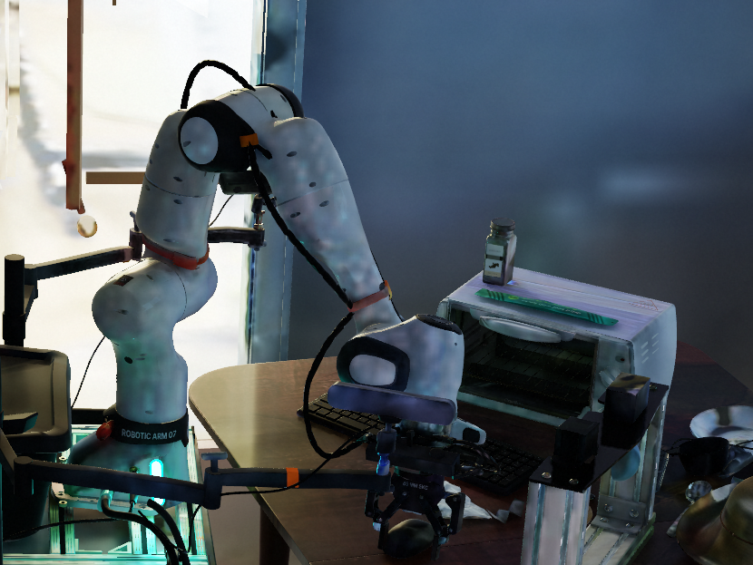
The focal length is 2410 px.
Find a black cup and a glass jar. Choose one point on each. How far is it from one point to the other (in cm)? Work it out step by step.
Black cup: pixel (702, 452), depth ≈ 407.1 cm
Glass jar: pixel (501, 266), depth ≈ 421.0 cm
Difference in the image plane ≈ 46.1 cm
Depth difference = 421.0 − 407.1 = 13.9 cm
Straight-line distance = √(difference in the image plane² + depth difference²) = √(46.1² + 13.9²) = 48.1 cm
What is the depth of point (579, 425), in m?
3.433
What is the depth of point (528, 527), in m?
3.399
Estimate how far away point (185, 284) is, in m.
3.678
